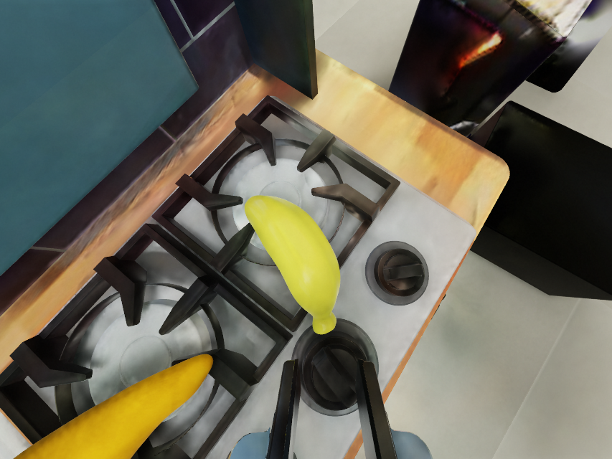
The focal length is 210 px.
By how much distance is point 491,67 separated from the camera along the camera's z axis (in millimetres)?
397

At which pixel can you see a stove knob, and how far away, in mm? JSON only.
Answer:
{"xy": [404, 269], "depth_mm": 134}

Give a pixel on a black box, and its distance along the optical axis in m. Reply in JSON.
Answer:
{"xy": [567, 187], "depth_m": 0.527}

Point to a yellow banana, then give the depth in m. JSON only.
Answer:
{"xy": [316, 270], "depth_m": 0.109}

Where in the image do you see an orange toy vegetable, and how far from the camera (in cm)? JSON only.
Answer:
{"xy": [113, 427], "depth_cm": 10.8}

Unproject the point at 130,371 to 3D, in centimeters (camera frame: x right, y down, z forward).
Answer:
(-11.3, 9.4, 15.1)

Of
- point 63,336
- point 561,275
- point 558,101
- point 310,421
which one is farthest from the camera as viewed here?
point 558,101

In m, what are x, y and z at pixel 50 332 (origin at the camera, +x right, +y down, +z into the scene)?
(-0.166, 0.068, 0.158)

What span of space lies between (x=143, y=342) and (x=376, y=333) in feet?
0.522

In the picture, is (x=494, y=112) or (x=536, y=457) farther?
(x=494, y=112)

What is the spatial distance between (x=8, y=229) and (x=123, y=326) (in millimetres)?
81

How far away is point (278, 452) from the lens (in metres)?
0.069

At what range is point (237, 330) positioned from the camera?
157 millimetres

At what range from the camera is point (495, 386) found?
0.602 metres

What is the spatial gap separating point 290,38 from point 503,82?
19.47 inches

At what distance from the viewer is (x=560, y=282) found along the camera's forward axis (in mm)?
543

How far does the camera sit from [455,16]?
399 mm

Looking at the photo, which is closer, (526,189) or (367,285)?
(367,285)

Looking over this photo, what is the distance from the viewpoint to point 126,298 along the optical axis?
149 millimetres

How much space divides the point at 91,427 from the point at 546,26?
0.680 metres

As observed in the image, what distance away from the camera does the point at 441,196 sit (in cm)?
17.9
